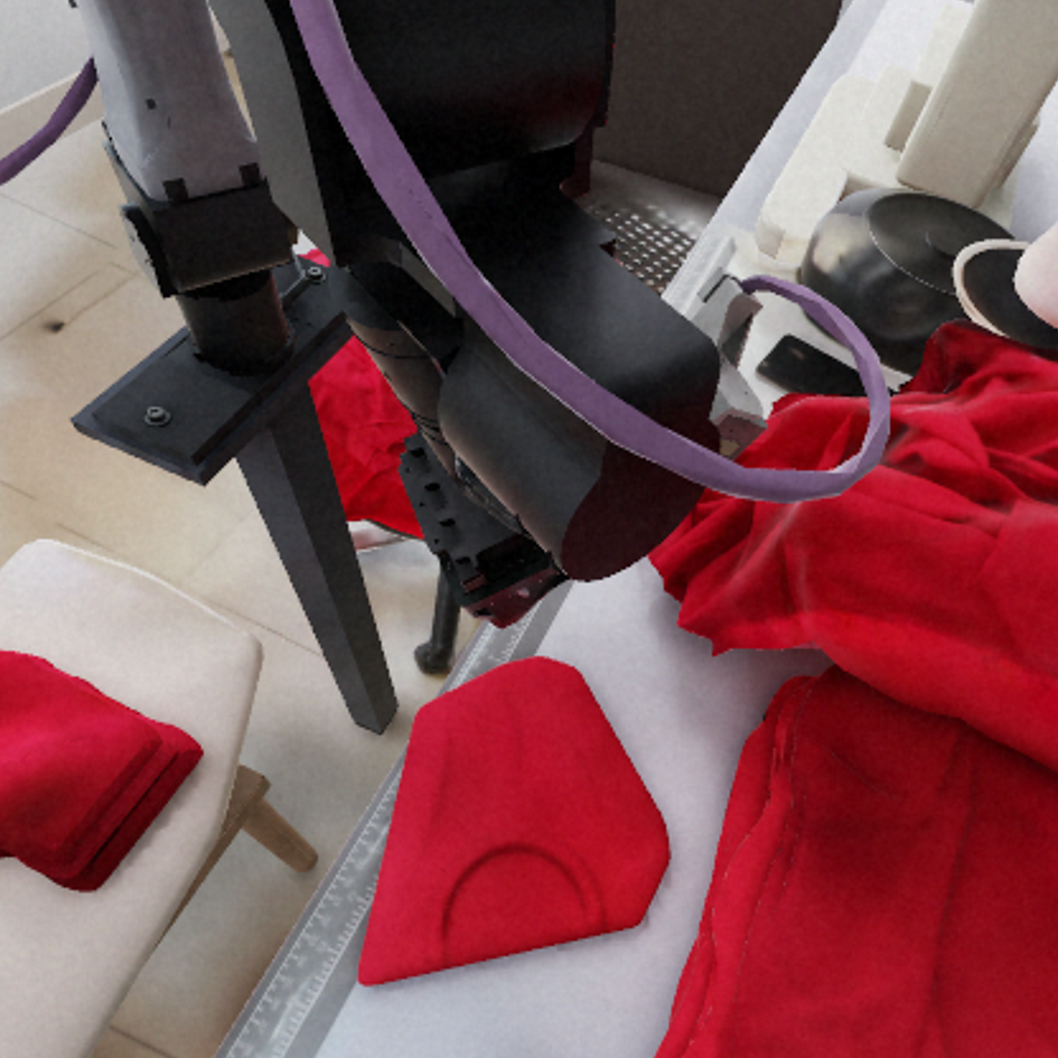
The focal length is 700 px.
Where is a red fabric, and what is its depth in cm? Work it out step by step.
Location: (553, 820)
Edges: (463, 684), (523, 953)
Size in the image = sqrt((523 - 463)^2 + (953 - 684)^2) = 276 px
Real size: about 15.1 cm
Depth = focal length * real size / size in the image = 700 * 15.1 / 276 = 38.3 cm
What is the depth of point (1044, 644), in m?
0.281
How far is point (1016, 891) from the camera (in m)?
0.343
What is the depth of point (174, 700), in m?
0.652
